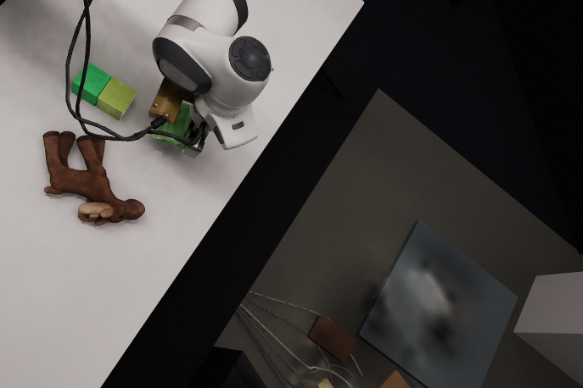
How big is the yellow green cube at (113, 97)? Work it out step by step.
True span ≈ 6.2 cm
Edges: (102, 90), (128, 106)
Span in the image = √((128 − 102)² + (106 − 90)²) = 31 px
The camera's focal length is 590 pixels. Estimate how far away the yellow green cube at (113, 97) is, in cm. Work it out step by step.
Depth = focal length × true span / span in the image = 590 × 6.2 / 31 = 118.0 cm
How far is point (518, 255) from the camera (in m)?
2.33
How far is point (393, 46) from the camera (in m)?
2.42
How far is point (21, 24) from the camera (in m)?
1.18
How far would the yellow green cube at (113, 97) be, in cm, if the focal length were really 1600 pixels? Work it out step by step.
Depth = focal length × true span / span in the image = 1600 × 6.2 / 31 = 320.0 cm
